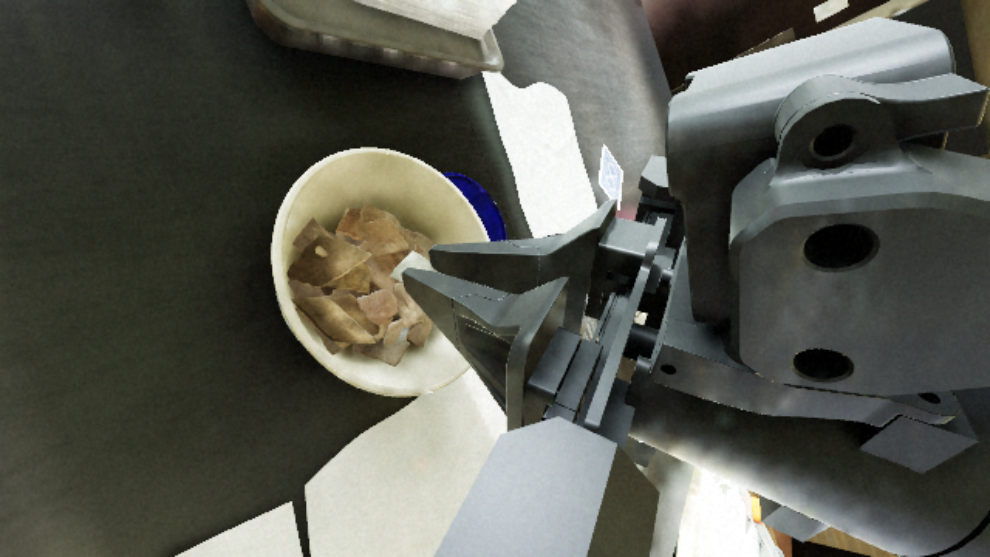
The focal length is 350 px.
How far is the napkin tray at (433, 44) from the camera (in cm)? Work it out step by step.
Physical span ≈ 19.1 cm
Opposite edges: (249, 10), (502, 57)
Span in the image = √((502 - 249)² + (57 - 10)²) = 257 px
Depth = focal length × physical span / span in the image = 350 × 19.1 / 257 = 26.0 cm
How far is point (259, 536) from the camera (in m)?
0.149
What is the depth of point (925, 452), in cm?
6.5
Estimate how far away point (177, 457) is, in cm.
13.9
